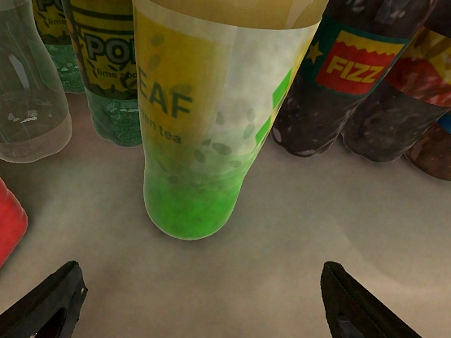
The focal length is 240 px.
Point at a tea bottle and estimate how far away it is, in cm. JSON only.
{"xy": [227, 2], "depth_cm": 5.8}
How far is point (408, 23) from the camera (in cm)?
14.3
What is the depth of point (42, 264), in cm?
14.4
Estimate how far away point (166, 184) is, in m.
0.122
